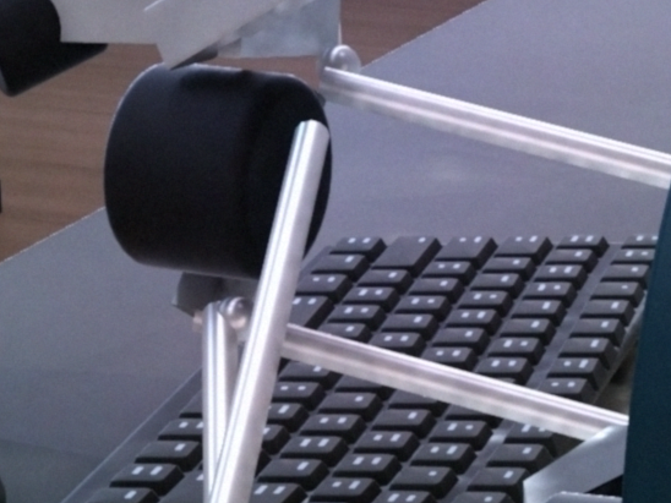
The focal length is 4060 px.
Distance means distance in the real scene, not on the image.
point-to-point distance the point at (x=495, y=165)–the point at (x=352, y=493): 39 centimetres
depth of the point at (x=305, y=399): 114 centimetres
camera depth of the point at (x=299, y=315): 123 centimetres
